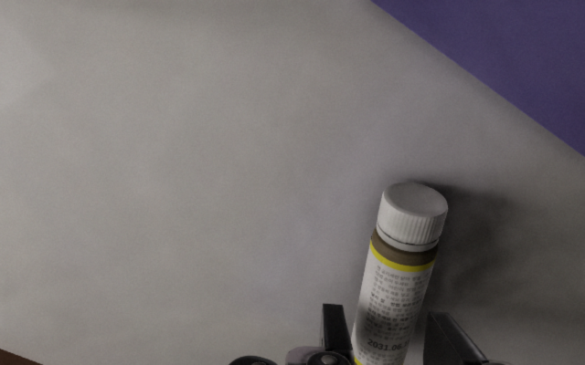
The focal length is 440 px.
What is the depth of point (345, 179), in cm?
14.9
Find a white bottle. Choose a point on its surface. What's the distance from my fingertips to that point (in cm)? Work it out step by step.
Where the fingertips would meet: pixel (383, 333), depth ≈ 16.2 cm
White bottle: pixel (379, 293), depth ≈ 14.9 cm
Ahead = object depth − fingertip depth = 14.9 − 16.2 = -1.3 cm
Right of the fingertips ≈ -0.4 cm
Down from the fingertips ≈ -1.8 cm
Straight-line distance = √(ahead² + right² + down²) = √((-1.3)² + (-0.4)² + (-1.8)²) = 2.3 cm
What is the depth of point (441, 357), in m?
0.14
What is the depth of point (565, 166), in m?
0.14
